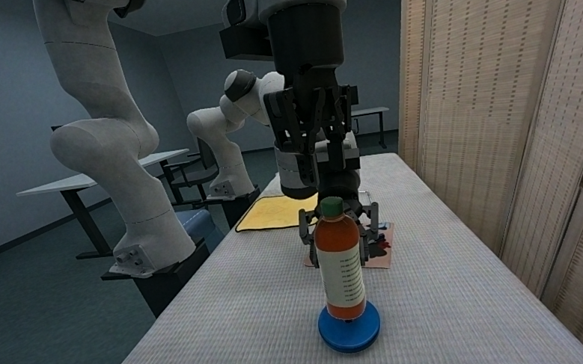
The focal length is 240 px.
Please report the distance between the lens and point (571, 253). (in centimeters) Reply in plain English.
Around 47.6 centimetres.

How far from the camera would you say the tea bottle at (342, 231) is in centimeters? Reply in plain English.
Depth: 30.1 centimetres.

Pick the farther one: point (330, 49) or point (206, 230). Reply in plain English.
That's point (206, 230).

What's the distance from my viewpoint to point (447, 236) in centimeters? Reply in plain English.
About 53.0 centimetres.

